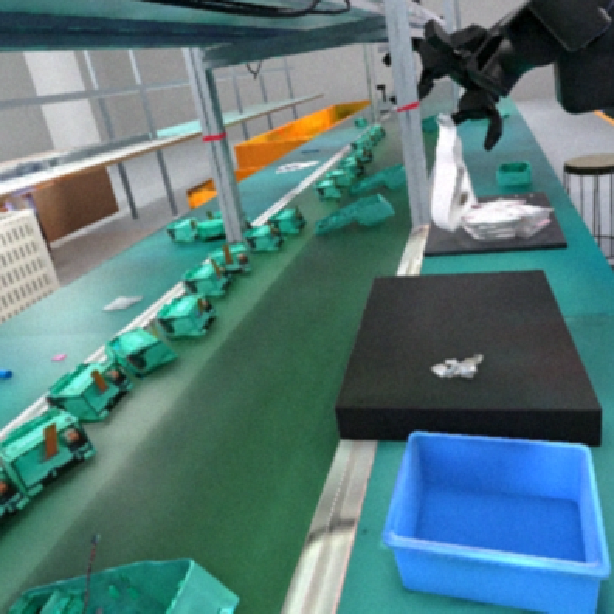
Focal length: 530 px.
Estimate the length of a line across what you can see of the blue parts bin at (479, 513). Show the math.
Real span: about 14.1 cm
Opposite edges: (387, 515), (604, 531)
Apparent span = sqrt((604 - 387)^2 + (531 - 515)^2) = 218 px
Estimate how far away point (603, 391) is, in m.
0.546
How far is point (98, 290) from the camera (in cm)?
108.9
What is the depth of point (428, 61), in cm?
119.8
